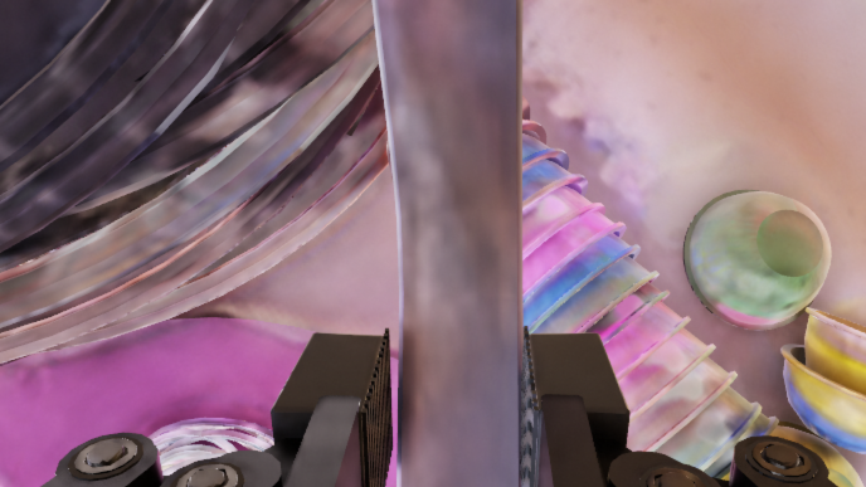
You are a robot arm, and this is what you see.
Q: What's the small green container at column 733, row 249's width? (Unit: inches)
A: 2.2 inches.
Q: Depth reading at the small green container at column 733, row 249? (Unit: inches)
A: 10.6 inches.
